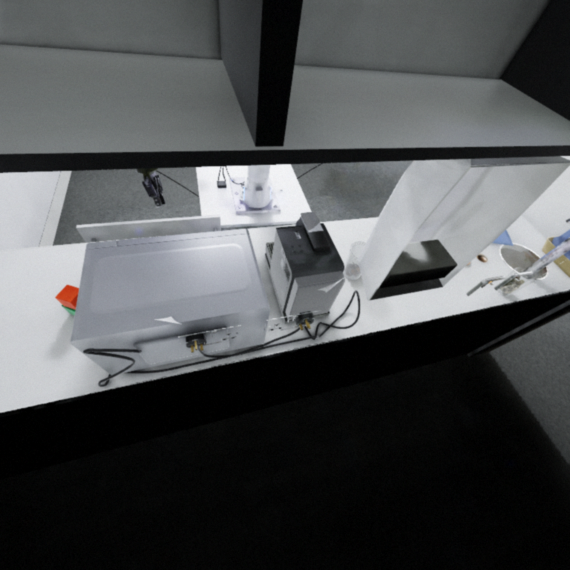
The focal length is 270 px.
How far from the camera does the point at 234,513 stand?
131.8 cm

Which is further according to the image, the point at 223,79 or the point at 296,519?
the point at 296,519

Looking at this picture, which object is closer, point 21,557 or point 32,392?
point 32,392

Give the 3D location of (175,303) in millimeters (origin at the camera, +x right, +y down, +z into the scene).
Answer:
(-262, 44, 646)

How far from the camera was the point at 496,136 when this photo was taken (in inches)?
16.19

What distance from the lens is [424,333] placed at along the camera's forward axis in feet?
3.77

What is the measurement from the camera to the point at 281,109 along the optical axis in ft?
0.89

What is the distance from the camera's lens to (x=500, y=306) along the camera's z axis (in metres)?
1.12

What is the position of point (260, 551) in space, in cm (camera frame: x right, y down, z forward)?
(-11.2, 123.7, 125.4)

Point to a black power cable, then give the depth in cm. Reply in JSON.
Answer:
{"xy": [314, 338], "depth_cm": 88.3}

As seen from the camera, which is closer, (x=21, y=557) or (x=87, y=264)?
(x=87, y=264)

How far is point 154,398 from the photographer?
888 mm

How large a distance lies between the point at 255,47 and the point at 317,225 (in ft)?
2.14

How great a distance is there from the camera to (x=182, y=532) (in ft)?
4.11

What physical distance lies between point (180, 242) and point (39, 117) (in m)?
0.48

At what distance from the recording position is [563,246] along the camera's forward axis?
1096 mm

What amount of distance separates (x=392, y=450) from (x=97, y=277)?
172.2 centimetres

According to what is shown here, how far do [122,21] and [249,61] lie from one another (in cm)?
26.7

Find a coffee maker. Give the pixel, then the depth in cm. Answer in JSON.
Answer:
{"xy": [302, 242], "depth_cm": 84.4}
